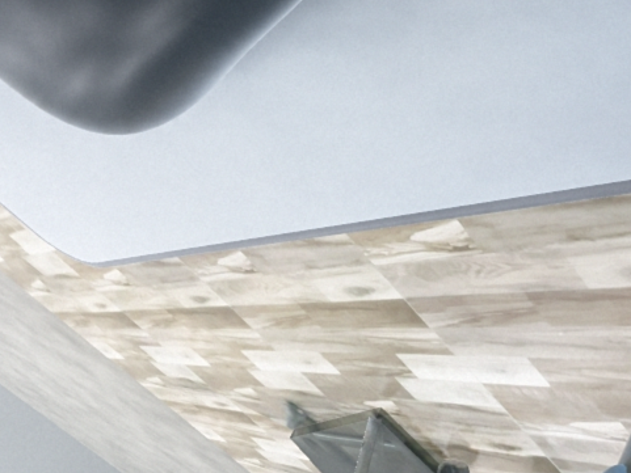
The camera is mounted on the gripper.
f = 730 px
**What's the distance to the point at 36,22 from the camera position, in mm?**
95 mm.

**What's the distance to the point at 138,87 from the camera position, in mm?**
103 mm.

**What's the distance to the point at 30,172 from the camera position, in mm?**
229 mm.

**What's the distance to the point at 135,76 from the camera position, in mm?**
100 mm.

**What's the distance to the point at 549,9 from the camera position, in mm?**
100 mm.

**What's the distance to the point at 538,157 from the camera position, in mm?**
124 mm.

